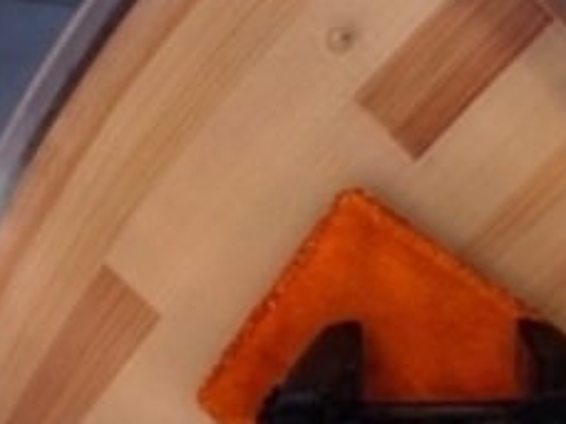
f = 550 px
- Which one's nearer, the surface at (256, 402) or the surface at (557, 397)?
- the surface at (557, 397)
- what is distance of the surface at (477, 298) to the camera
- 0.169m
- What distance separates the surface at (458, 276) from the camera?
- 0.169m
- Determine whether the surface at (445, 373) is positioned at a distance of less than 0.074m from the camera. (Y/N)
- N
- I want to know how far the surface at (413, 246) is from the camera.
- 0.169m
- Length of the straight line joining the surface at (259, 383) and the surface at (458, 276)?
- 0.077m
